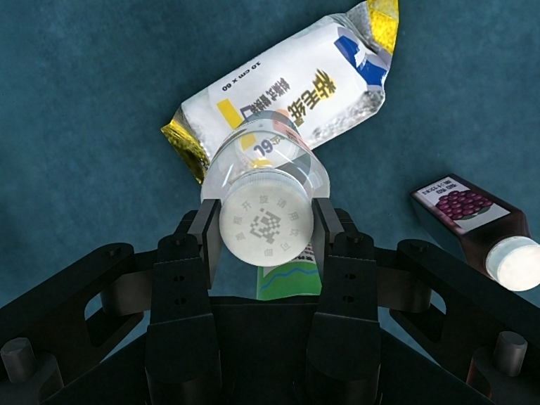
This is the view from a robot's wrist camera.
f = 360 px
camera-to-dark purple grape juice bottle seen at <475, 226> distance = 303 millimetres.
camera-to-spot at <230, 226> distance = 150 millimetres.
camera-to-spot at <370, 3> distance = 335 millimetres.
camera-to-spot at <300, 112> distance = 343 millimetres.
camera-to-spot at <30, 337> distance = 78 millimetres.
